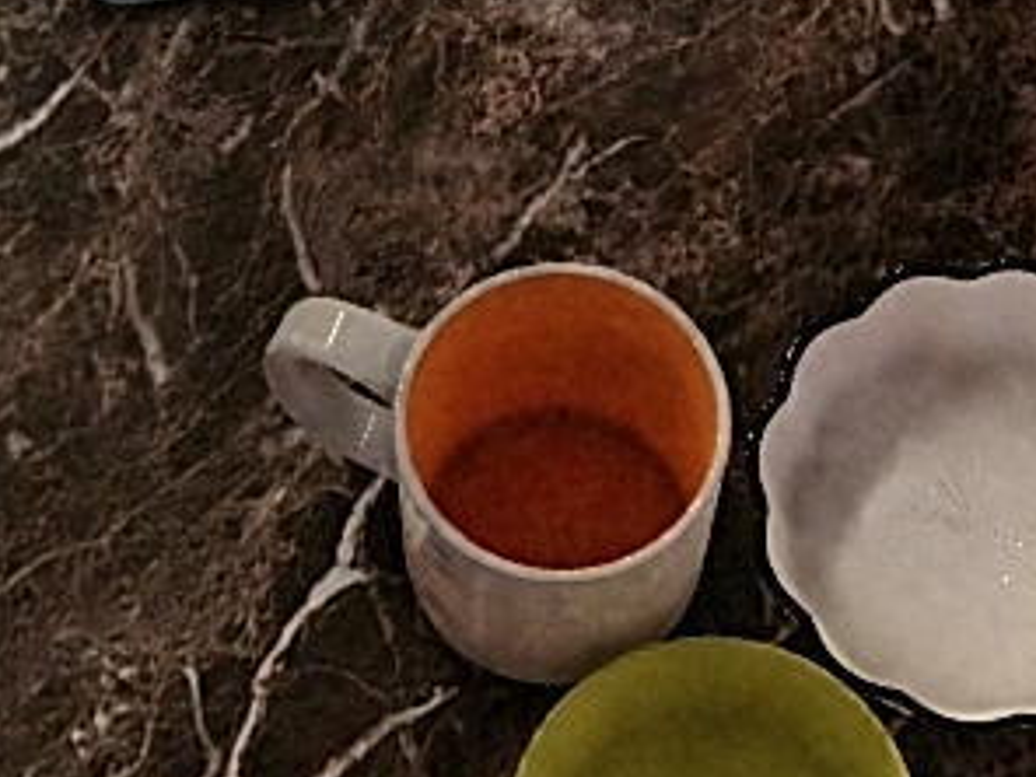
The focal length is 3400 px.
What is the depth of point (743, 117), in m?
1.050
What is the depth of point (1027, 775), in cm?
98.0
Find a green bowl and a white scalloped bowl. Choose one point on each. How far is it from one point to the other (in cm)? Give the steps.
Green bowl: at (708, 771), depth ≈ 96.5 cm
White scalloped bowl: at (1013, 537), depth ≈ 99.9 cm
Difference across the image ≈ 11.0 cm
Depth difference = 99.9 - 96.5 = 3.4 cm
Distance = √(difference across the image² + depth difference²) = √(11.0² + 3.4²) = 11.5 cm
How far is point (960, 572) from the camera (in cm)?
99.4
